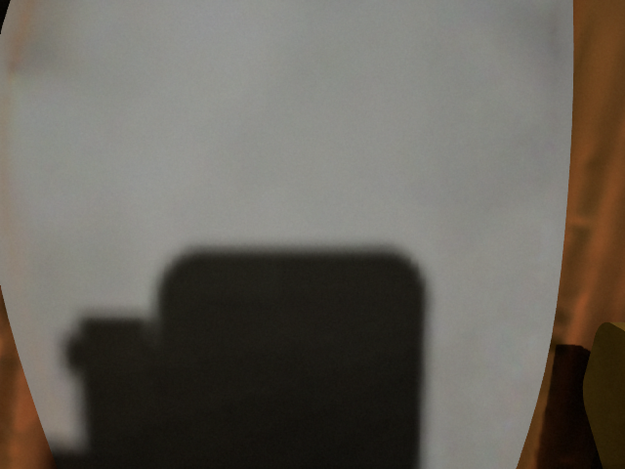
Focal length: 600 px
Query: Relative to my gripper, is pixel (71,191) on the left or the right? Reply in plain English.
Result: The lateral correction needed for pixel (71,191) is to the left.
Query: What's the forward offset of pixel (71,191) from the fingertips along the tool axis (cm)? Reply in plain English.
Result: For the fingertips to be even with pixel (71,191), the arm must advance 1.6 cm.
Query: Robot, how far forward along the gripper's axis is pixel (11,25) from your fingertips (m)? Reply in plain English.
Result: The fingertips would draw level with pixel (11,25) after a forward move of 0.024 m.
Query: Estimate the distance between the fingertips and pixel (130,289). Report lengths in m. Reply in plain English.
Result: Pixel (130,289) lies roughly 0.023 m from the fingertips.
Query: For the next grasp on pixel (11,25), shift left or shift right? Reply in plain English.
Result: To center on pixel (11,25), the arm must translate left.
